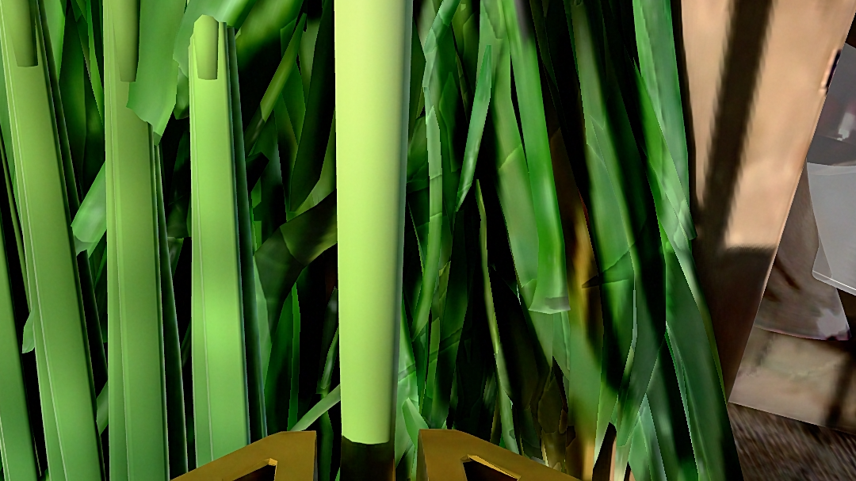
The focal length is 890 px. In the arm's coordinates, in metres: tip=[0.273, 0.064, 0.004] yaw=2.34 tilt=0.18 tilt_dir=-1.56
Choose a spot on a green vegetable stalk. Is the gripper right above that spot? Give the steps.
Green vegetable stalk: at (156, 395)
Where the gripper would land: (413, 165)
Gap right in the image ~ -0.044 m
Gap up in the image ~ -0.034 m
Image right, in the arm's axes = (cos(yaw), sin(yaw)) = (cos(2.34), sin(2.34)) = (-0.696, 0.718)
Image up, in the arm's axes = (-sin(yaw), cos(yaw)) = (-0.718, -0.696)
Move = gap right * image right + gap up * image up = -0.044 * (-0.696, 0.718) + (-0.034) * (-0.718, -0.696) = (0.055, -0.008) m
Goal = tip + move = (0.273, 0.064) + (0.055, -0.008) = (0.328, 0.056) m
Length of the move = sqrt(0.055**2 + (-0.008)**2) = 0.056 m
Lined up (within 0.02 m)? 0.056 >= 0.02, so no
